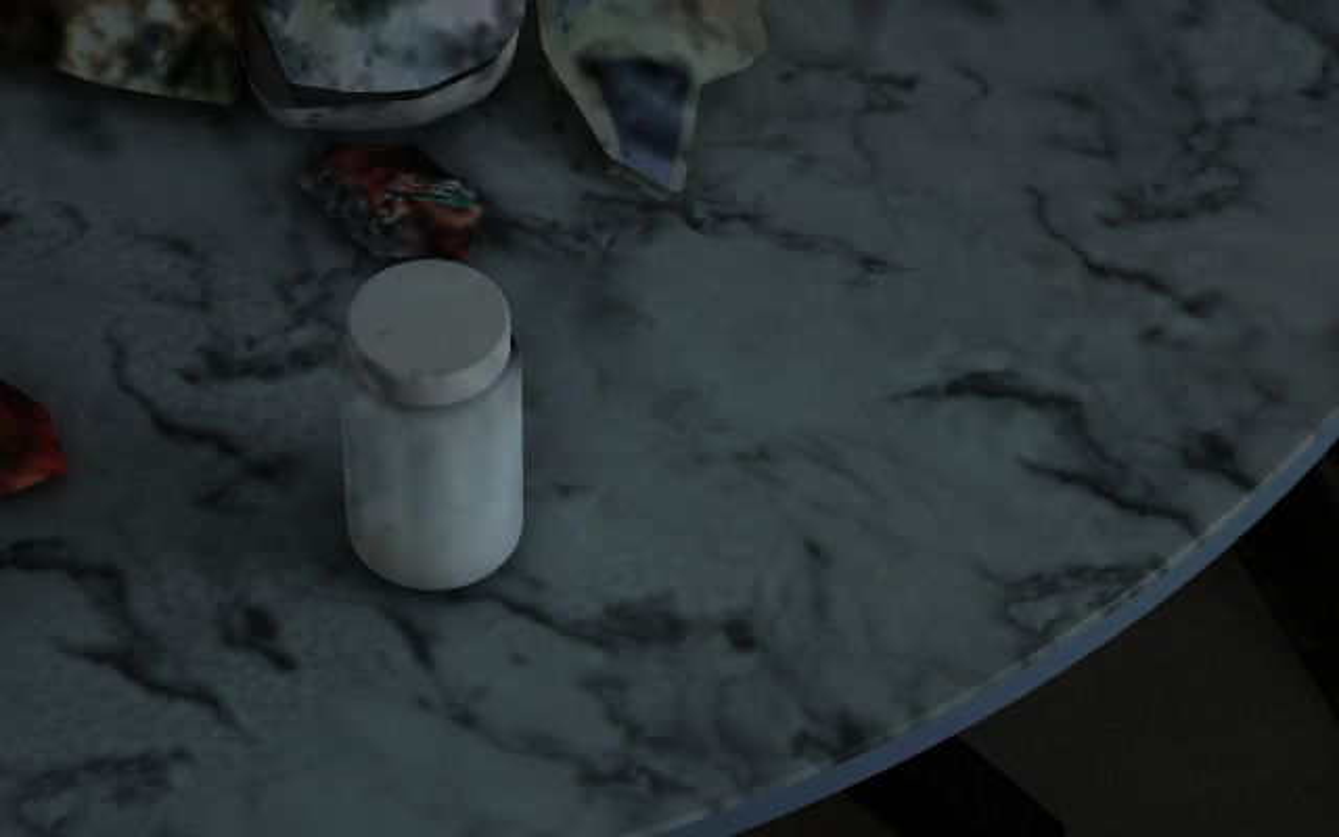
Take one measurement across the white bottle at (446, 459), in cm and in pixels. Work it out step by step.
Physical span ≈ 5.3 cm
Edge pixels: (343, 462), (522, 458)
Apparent span = √((522 − 343)² + (462 − 458)²) = 179 px
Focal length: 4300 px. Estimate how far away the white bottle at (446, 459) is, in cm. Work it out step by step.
Distance from the camera = focal length × physical span / apparent span = 4300 × 5.3 / 179 = 127.3 cm
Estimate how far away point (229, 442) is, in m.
1.320
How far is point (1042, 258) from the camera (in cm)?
138.1
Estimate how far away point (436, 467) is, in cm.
123.8
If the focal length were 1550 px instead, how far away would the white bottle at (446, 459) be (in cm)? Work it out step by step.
Distance from the camera = focal length × physical span / apparent span = 1550 × 5.3 / 179 = 45.9 cm
